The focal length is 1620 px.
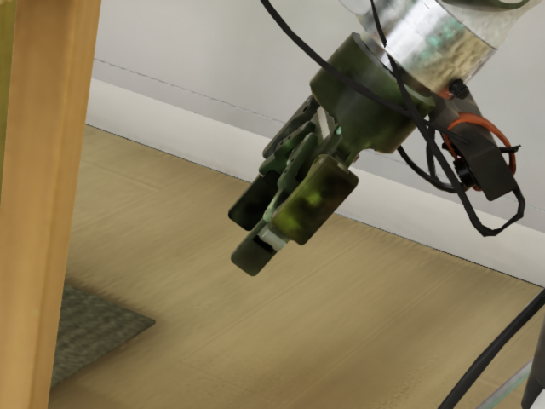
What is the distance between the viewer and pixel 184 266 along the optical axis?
8.964 ft

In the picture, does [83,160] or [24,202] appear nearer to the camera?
[24,202]

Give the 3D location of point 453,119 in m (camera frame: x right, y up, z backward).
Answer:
(0.119, 0.056, -1.070)

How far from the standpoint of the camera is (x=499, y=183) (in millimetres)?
1060

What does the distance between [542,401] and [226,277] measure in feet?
7.16

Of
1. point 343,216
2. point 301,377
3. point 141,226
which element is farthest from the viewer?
point 343,216

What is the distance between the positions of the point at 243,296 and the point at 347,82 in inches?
64.01

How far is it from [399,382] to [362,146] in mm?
1449

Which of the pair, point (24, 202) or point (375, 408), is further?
point (375, 408)

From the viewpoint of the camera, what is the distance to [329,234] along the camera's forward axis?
116.83 inches

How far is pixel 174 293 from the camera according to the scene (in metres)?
2.63

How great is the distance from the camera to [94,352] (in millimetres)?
2382

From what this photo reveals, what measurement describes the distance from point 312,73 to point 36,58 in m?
2.12

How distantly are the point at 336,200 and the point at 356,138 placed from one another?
4.8 centimetres

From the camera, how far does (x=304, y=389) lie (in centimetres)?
240.3

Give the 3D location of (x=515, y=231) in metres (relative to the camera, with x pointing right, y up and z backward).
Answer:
(0.436, -0.048, -2.906)

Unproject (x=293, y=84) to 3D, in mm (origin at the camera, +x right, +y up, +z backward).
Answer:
(39, 225, -3040)

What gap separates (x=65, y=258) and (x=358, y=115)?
8.60 inches

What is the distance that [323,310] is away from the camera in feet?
8.74

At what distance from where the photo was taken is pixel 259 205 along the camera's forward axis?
45.71 inches

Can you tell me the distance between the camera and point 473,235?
2.95m

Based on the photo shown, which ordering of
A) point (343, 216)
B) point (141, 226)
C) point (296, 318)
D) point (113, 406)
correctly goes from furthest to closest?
point (343, 216), point (141, 226), point (296, 318), point (113, 406)

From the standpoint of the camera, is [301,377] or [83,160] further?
[83,160]
